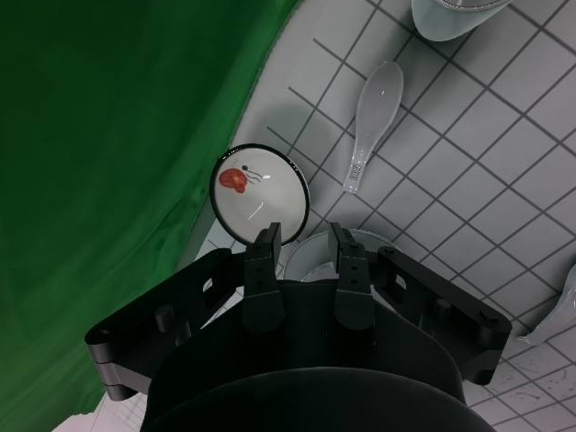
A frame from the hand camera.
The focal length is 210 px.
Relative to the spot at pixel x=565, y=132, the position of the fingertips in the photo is lower.
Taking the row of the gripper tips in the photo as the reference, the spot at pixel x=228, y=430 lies below it.
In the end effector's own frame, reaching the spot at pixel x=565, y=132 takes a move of 0.22 m to the right, 0.08 m up and 0.03 m forward.
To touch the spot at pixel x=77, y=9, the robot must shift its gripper 0.12 m to the left, 0.14 m up and 0.01 m forward.
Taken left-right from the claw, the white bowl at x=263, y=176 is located 0.05 m to the left.
